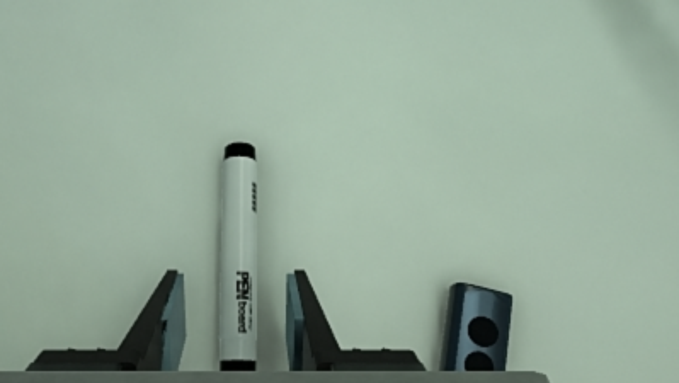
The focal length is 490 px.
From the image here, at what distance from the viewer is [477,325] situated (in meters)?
0.222

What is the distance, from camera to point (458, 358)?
21.7 centimetres

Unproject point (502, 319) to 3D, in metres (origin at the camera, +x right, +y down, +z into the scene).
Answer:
(0.068, 0.056, 0.226)

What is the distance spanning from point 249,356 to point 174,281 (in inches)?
1.95

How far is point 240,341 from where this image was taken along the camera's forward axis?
20.0 cm

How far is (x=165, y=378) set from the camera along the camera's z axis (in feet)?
0.346

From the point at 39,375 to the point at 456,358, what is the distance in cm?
16.7

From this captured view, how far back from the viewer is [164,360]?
0.482 feet

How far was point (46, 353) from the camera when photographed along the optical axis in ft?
0.378

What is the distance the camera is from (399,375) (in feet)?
0.382

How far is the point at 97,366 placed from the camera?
0.367ft

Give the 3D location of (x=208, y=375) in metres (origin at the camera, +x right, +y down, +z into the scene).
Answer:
(-0.031, 0.043, 0.108)
